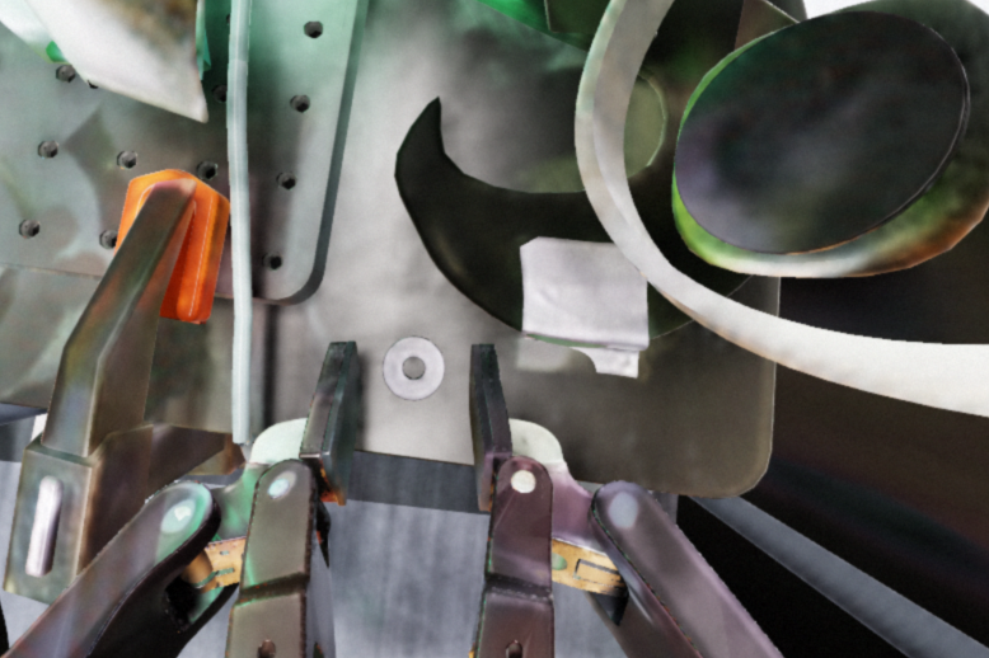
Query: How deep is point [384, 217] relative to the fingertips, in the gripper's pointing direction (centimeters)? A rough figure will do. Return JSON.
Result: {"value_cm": 4}
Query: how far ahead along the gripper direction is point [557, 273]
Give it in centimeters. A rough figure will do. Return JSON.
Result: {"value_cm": 2}
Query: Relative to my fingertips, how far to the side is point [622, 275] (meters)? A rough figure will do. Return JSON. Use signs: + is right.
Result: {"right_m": 0.06}
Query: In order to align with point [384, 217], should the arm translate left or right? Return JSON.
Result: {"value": "left"}
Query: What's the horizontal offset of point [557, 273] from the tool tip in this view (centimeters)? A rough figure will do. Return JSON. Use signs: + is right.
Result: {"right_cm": 4}
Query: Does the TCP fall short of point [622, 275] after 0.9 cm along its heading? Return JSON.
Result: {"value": true}
